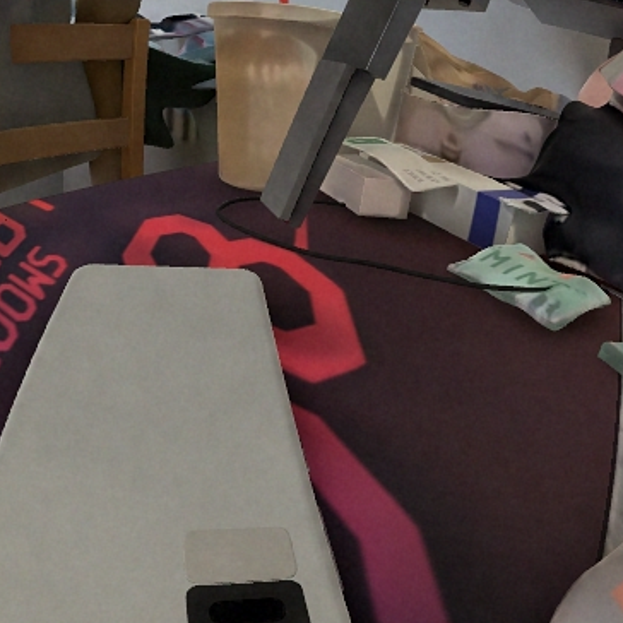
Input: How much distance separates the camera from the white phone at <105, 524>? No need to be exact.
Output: About 0.08 m.
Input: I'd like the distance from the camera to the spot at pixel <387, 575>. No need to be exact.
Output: About 0.09 m.
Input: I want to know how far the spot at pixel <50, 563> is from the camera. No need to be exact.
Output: About 0.07 m.
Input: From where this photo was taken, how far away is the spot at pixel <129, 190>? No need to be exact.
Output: About 0.27 m.
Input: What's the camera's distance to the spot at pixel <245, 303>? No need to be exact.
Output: About 0.16 m.
